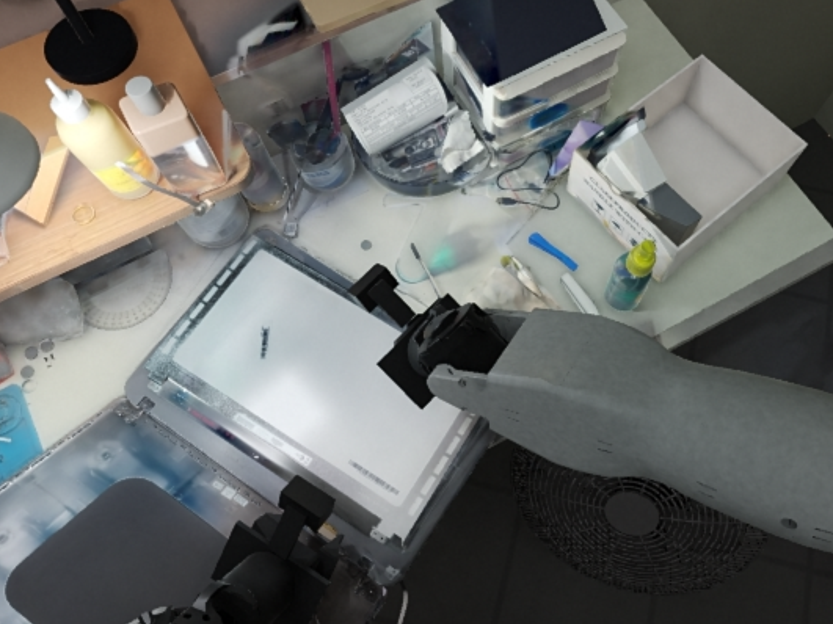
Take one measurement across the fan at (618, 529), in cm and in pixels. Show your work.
Actual span ≈ 44.3 cm
Edge pixels: (516, 502), (749, 564)
Span in pixels = sqrt((749 - 516)^2 + (564 - 502)^2) = 241 px
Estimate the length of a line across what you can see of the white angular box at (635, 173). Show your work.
Actual span ≈ 6.9 cm
Edge pixels: (616, 147), (650, 192)
Span in pixels = sqrt((650 - 616)^2 + (192 - 147)^2) = 56 px
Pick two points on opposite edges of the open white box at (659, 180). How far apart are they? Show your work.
Actual span ≈ 24.2 cm
Edge pixels: (604, 227), (754, 100)
Span in pixels = sqrt((754 - 604)^2 + (227 - 100)^2) = 197 px
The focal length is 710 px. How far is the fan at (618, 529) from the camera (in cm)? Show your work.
Depth = focal length * actual span / span in pixels = 710 * 44.3 / 241 = 130.5 cm
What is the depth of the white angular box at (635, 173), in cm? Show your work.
Depth = focal length * actual span / span in pixels = 710 * 6.9 / 56 = 87.5 cm
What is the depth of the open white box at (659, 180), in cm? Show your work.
Depth = focal length * actual span / span in pixels = 710 * 24.2 / 197 = 87.2 cm
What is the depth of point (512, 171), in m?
0.93
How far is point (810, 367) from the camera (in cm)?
174.6
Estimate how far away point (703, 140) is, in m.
0.95
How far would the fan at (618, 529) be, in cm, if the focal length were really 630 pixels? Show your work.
Depth = focal length * actual span / span in pixels = 630 * 44.3 / 241 = 115.8 cm
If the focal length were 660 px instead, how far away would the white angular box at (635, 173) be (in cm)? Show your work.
Depth = focal length * actual span / span in pixels = 660 * 6.9 / 56 = 81.3 cm
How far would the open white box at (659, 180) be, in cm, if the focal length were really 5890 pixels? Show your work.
Depth = focal length * actual span / span in pixels = 5890 * 24.2 / 197 = 723.5 cm
